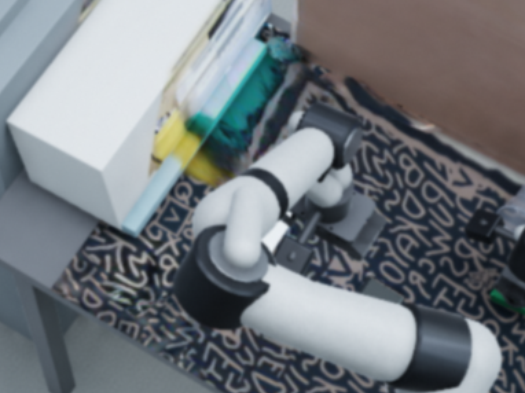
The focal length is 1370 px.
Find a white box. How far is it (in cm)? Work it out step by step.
Pixel: (84, 103)
Endpoints: (86, 18), (222, 113)
Apparent size = sqrt((222 - 86)^2 + (113 - 18)^2) = 166 px
Real size ≈ 25.6 cm
Distance = focal length * real size / apparent size = 1370 * 25.6 / 166 = 211.3 cm
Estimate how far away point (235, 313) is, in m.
1.323
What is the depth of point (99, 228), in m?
2.048
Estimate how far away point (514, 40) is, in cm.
186.0
